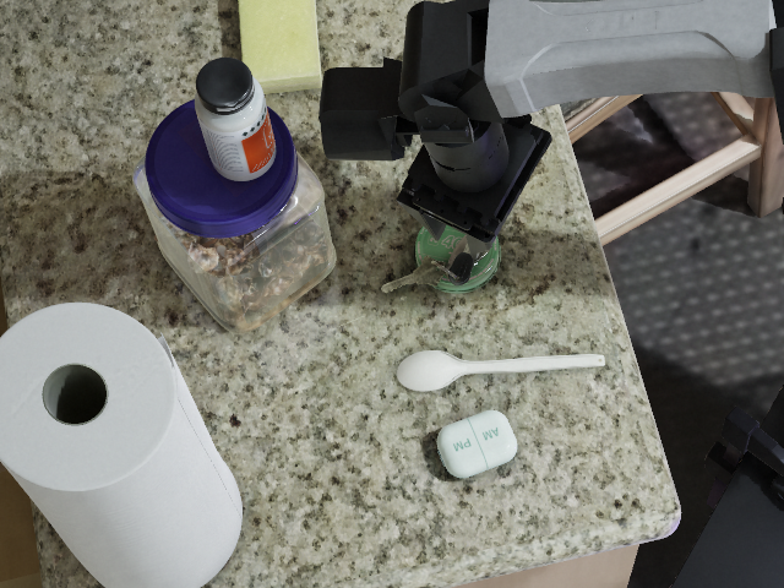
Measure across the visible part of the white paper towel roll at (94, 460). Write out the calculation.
True size ≈ 12.8 cm
Edges: (27, 494), (198, 409)
Size in pixels = √((198 - 27)² + (494 - 409)²) = 191 px
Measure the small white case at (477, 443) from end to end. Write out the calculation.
True size ≈ 6.1 cm
Edges: (440, 458), (511, 430)
Size in pixels = √((511 - 440)² + (458 - 430)²) = 76 px
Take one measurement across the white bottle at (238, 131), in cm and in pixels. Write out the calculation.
True size ≈ 4.9 cm
Edges: (204, 140), (270, 123)
Size in pixels = √((270 - 204)² + (140 - 123)²) = 68 px
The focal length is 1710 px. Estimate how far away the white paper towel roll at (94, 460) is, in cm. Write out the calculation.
Distance from the camera = focal length × true size / size in pixels = 1710 × 12.8 / 191 = 114.6 cm
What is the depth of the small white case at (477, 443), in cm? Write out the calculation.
Distance from the camera = focal length × true size / size in pixels = 1710 × 6.1 / 76 = 137.2 cm
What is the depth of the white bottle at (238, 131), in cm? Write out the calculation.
Distance from the camera = focal length × true size / size in pixels = 1710 × 4.9 / 68 = 123.2 cm
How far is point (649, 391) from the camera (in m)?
2.410
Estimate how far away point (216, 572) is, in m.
1.334
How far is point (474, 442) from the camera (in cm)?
134.8
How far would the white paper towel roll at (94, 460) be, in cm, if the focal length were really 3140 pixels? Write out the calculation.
Distance from the camera = focal length × true size / size in pixels = 3140 × 12.8 / 191 = 210.4 cm
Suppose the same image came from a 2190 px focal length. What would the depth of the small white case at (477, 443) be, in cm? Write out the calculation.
Distance from the camera = focal length × true size / size in pixels = 2190 × 6.1 / 76 = 175.8 cm
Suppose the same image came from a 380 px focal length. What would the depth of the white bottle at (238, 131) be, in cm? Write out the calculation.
Distance from the camera = focal length × true size / size in pixels = 380 × 4.9 / 68 = 27.4 cm
